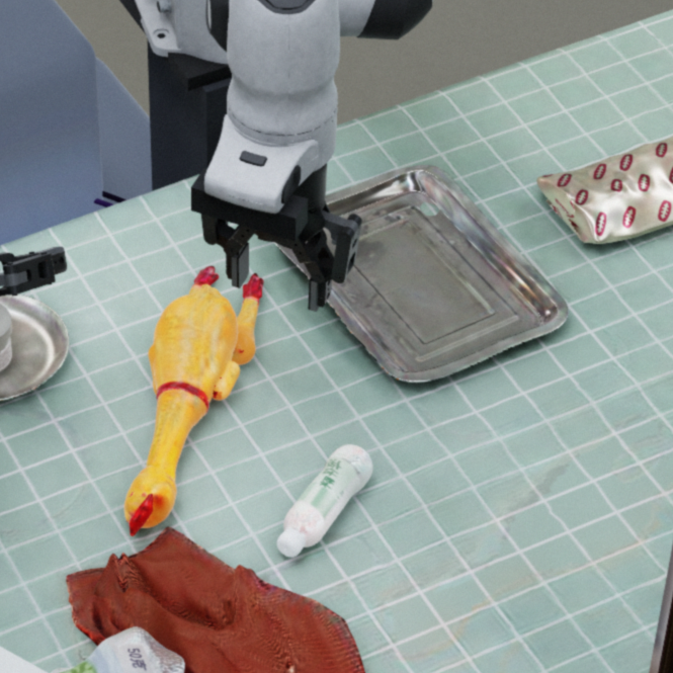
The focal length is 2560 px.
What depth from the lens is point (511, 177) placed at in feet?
8.061

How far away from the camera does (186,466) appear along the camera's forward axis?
2.183 m

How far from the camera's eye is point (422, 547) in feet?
6.986

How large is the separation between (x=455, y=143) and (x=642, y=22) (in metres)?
0.276

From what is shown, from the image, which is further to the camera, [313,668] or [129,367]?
[129,367]

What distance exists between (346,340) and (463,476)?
0.190 metres

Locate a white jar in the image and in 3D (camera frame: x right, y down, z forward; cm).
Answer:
[4,352], at (-29.1, 1.4, 224.1)

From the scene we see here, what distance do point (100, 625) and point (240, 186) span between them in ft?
1.223

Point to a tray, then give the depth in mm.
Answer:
(456, 298), 2337 mm

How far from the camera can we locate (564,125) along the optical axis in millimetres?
2513

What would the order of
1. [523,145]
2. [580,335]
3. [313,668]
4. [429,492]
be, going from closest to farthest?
[313,668] < [429,492] < [580,335] < [523,145]

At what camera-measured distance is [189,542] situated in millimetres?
2121

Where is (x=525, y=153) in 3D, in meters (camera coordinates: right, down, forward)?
(0.183, -0.177, 2.483)

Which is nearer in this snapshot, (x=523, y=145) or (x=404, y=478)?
(x=404, y=478)

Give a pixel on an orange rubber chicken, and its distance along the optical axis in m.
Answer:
(189, 377), 2.196 m

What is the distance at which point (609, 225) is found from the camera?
237.3cm

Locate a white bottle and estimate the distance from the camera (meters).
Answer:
(316, 520), 2.103 meters

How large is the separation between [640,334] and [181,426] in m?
0.435

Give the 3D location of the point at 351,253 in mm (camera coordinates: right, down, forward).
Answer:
(13, -69, 2115)

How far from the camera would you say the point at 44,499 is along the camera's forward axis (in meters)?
2.154

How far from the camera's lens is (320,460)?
7.191ft

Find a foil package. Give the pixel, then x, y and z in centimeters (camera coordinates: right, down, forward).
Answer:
(592,192), at (23.8, -13.4, 238.4)
